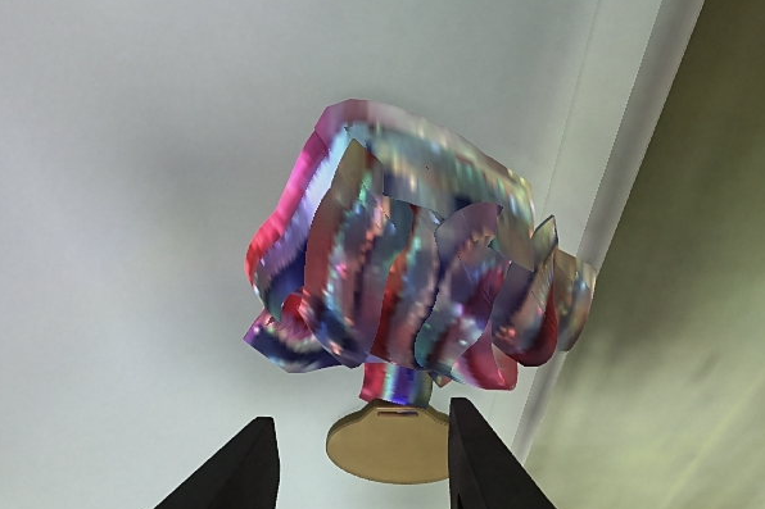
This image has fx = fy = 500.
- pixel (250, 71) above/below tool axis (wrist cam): up by 61 millimetres
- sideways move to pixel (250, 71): left by 14 millimetres
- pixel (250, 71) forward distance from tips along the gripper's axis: 8 millimetres
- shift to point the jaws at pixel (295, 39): left by 7 millimetres; up by 65 millimetres
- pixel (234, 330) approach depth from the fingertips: 22 millimetres
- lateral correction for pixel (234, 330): left by 29 millimetres
